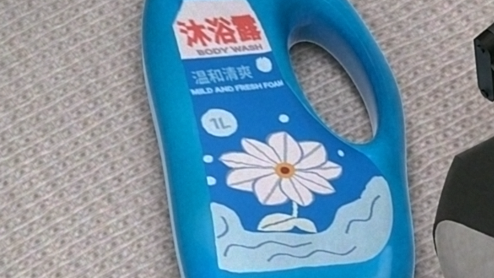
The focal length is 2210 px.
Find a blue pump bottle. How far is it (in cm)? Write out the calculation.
Location: (329, 261)
Edge pixels: (158, 140), (400, 96)
Apparent size = √((400 - 158)² + (140 - 96)²) = 246 px
True size ≈ 13.3 cm
Depth = focal length · true size / apparent size = 2210 · 13.3 / 246 = 119.5 cm
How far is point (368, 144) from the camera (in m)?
1.176
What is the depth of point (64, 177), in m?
1.224
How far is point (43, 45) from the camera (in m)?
1.258
